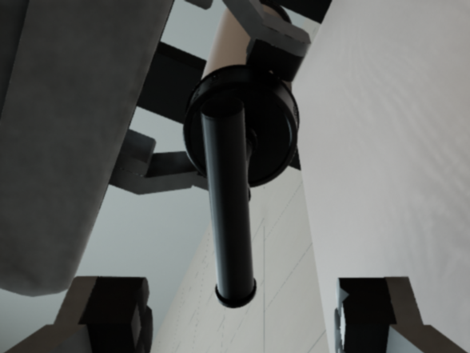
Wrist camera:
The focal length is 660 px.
How far apart sideways are the gripper tips and the point at (361, 202), and in what direction in inches?
3.3 right
How far must you still advance to be level with the white air pump located at (262, 142) in inches? Digits only.
3.3
Ignoring left-right and up-down, how far ahead of the fingers along the gripper's pointing direction is the point at (415, 198) in inches? Digits only.
11.7
How far sideways must you move the gripper to be aligned with the point at (415, 198) in inches?
4.3 right
how far forward must the claw go to be level with the point at (361, 202)
Measure in inches. Digits only.
15.1
